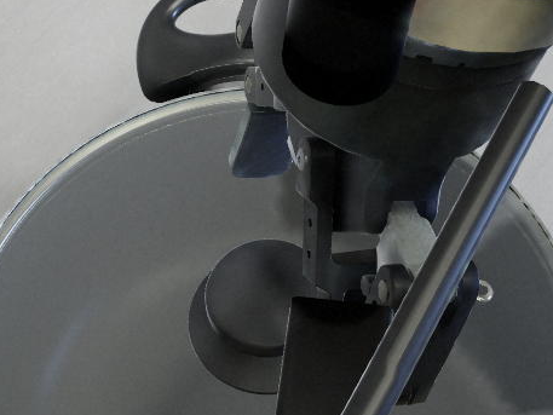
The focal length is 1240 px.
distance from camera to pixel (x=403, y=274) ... 31 cm
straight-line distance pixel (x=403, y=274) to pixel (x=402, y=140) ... 3 cm
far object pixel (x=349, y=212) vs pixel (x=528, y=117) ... Pixel (x=349, y=212)
